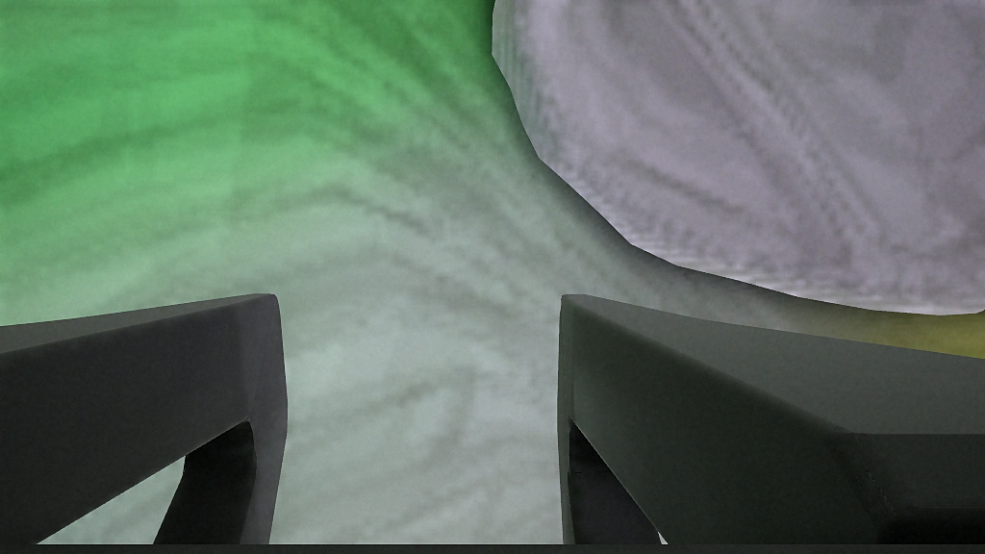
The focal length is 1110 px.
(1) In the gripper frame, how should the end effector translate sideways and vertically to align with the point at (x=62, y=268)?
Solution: 5.8 centimeters to the left, 1.6 centimeters down.
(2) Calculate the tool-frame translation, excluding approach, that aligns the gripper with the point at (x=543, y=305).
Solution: 1.6 centimeters to the right, 3.4 centimeters down.
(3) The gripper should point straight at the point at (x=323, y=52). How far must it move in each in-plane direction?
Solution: 2.2 centimeters to the left, 1.0 centimeters up.
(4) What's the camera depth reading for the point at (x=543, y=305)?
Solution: 20.0 centimeters.
